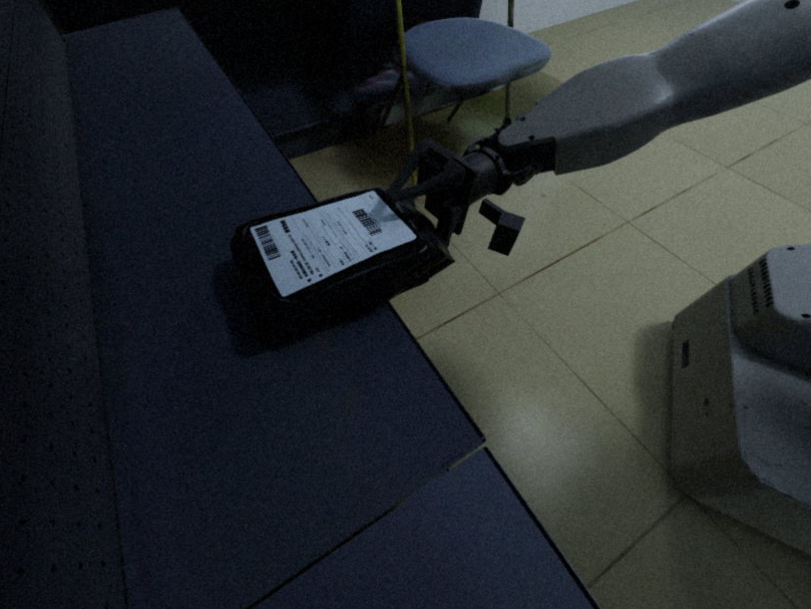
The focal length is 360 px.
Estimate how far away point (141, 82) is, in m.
0.722
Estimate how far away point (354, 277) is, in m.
0.352
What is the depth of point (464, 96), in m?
1.560
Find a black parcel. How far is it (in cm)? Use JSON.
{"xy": [363, 233], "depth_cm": 38.4}
